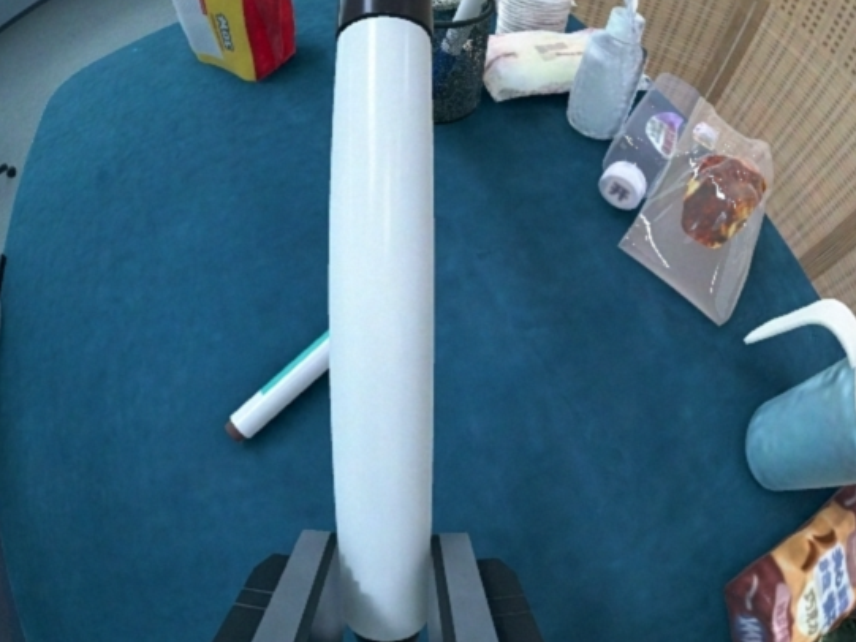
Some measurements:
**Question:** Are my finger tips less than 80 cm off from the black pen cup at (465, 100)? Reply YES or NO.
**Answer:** YES.

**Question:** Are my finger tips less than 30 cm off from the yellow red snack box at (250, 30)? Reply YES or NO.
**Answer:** NO.

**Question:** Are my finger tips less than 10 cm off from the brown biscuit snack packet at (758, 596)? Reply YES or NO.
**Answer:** NO.

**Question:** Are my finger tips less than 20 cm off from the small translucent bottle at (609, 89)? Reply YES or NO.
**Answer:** NO.

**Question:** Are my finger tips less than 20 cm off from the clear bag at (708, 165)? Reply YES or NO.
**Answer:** NO.

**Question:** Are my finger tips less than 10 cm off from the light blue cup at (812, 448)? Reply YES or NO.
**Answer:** NO.

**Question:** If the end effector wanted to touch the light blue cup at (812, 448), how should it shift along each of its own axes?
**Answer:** 21.8 cm right; 3.1 cm down; 8.2 cm forward.

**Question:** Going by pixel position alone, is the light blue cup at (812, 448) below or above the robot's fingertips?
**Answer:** Above.

